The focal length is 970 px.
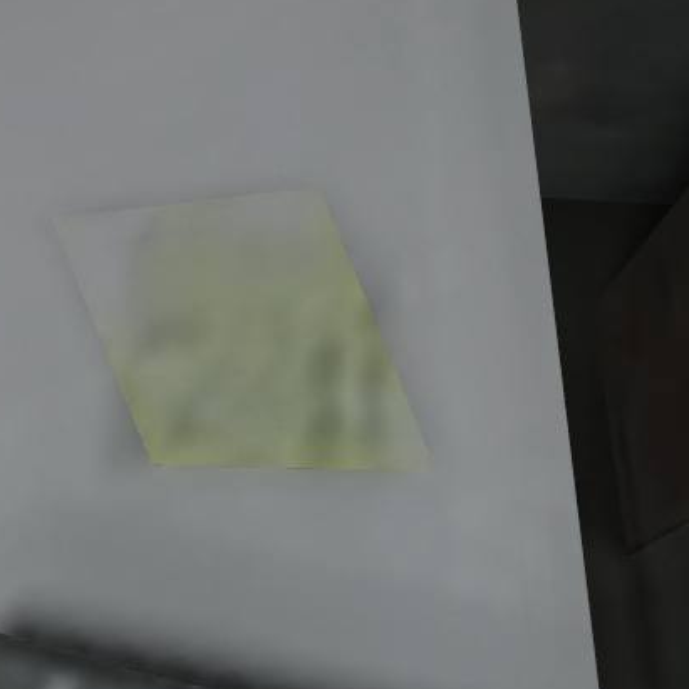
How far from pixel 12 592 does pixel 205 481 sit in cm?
5.3

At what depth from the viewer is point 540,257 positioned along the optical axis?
0.946 ft

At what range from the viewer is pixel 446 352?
0.890 feet

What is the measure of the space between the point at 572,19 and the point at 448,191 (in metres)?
0.709

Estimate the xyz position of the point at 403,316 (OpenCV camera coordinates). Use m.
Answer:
(0.016, -0.008, 0.274)

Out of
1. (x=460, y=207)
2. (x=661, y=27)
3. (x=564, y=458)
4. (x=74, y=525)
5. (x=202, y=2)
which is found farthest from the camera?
(x=661, y=27)

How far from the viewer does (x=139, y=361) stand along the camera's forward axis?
255 mm

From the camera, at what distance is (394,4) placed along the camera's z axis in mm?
323

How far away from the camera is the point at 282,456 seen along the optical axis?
0.819ft

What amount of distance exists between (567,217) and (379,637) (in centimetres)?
102.5

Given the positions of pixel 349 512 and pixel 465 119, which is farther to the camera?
pixel 465 119

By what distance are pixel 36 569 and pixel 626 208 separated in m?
1.095

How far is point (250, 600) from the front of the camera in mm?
236

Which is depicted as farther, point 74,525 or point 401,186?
point 401,186

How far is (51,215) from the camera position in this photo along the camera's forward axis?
0.894 feet

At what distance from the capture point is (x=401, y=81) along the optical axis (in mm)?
309

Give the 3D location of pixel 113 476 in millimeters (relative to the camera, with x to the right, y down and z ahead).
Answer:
(-59, 34, 244)
